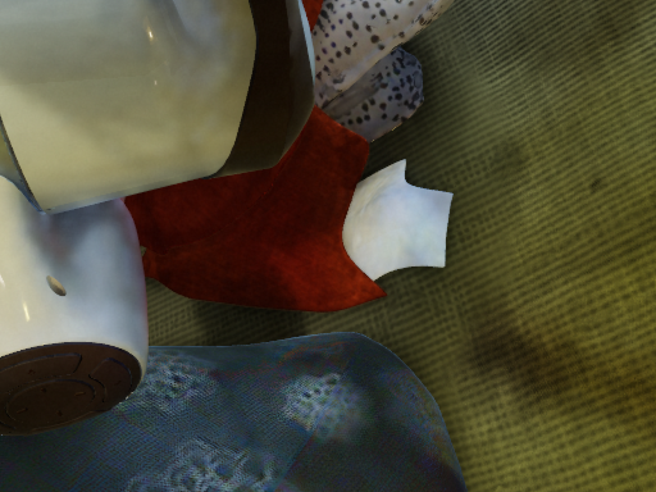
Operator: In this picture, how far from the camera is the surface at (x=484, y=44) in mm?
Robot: 577 mm.
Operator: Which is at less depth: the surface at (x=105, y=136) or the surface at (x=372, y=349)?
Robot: The surface at (x=105, y=136).
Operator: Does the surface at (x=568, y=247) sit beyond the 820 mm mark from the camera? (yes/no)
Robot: No.
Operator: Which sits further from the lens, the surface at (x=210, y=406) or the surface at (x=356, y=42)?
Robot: The surface at (x=356, y=42).
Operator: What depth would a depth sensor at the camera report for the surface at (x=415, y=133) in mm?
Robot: 590 mm.
